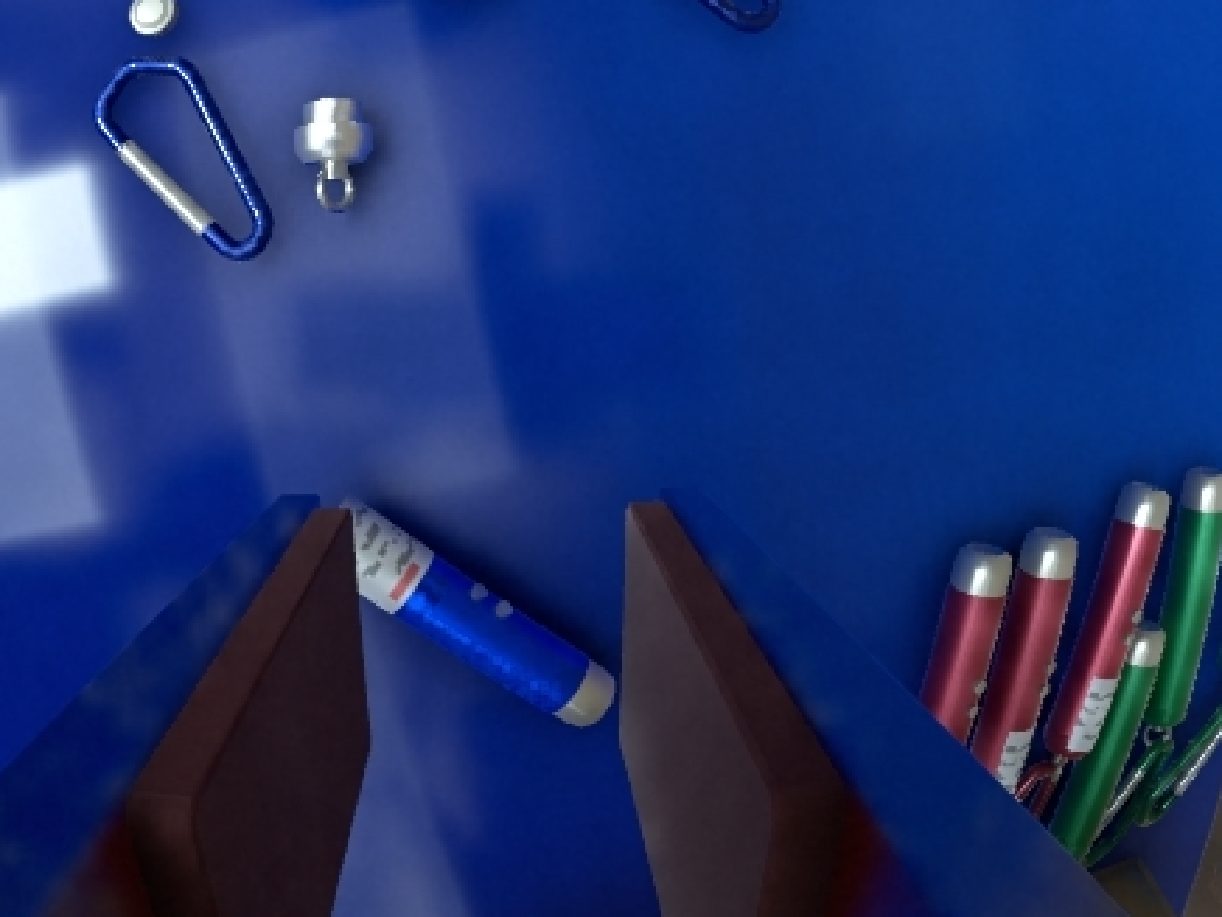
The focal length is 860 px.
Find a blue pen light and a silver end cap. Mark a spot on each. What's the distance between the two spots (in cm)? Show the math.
Blue pen light: pixel (393, 581), depth: about 14.3 cm
Silver end cap: pixel (320, 136), depth: about 13.3 cm
Gap in the image plane: about 7.4 cm
Depth gap = 14.3 - 13.3 = 1.0 cm
Total distance = sqrt(gap in the image plane^2 + depth gap^2) = sqrt(7.4^2 + 1.0^2) = 7.5 cm
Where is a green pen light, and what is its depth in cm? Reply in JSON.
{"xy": [1200, 506], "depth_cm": 14.7}
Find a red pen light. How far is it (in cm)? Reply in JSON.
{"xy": [1128, 598], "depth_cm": 14.7}
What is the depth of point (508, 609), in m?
0.147
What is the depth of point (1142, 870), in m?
0.166
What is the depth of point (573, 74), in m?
0.144
